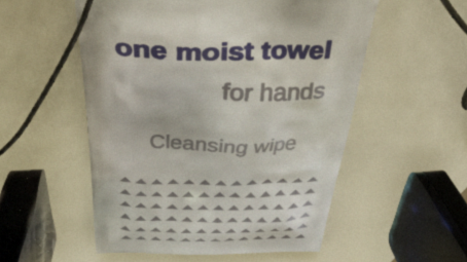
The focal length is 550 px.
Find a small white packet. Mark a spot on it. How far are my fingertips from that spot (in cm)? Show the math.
Where the fingertips would meet: pixel (222, 175), depth ~ 12.7 cm
Small white packet: pixel (240, 73), depth ~ 12.6 cm
Forward = object depth - fingertip depth = 12.6 - 12.7 = -0.1 cm
Right of the fingertips ~ 0.4 cm
Down from the fingertips ~ -2.4 cm
Total distance = sqrt(forward**2 + right**2 + down**2) = sqrt((-0.1)**2 + 0.4**2 + (-2.4)**2) = 2.4 cm
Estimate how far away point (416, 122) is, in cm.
13.7
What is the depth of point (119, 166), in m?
0.144
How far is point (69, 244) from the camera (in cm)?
16.4
